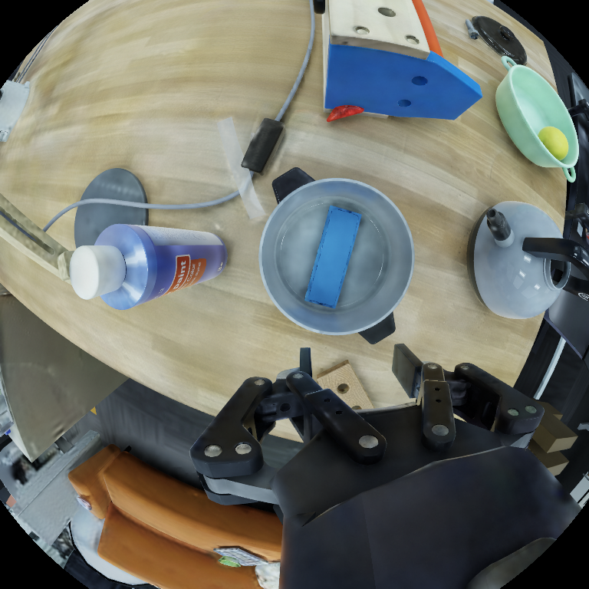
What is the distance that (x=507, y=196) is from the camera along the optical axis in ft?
0.698

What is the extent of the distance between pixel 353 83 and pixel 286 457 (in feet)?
5.068

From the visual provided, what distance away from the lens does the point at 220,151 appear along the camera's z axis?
230 millimetres

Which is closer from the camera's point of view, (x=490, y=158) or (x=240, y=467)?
(x=240, y=467)

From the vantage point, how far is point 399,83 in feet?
0.465

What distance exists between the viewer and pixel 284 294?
0.226 metres

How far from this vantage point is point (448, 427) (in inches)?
2.48

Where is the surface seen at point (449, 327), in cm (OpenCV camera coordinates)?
(18.1, 3.9, 25.0)

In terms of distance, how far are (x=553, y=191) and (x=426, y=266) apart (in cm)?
27.8

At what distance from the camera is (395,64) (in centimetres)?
11.7

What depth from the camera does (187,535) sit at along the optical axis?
3.224 ft

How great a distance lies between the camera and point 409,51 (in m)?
0.098

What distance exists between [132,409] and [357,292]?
1675mm

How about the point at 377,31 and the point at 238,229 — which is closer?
the point at 377,31

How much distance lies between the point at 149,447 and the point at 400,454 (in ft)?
6.351

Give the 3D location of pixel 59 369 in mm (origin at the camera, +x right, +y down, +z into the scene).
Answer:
(-804, 256, 545)

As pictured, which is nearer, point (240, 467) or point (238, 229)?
point (240, 467)
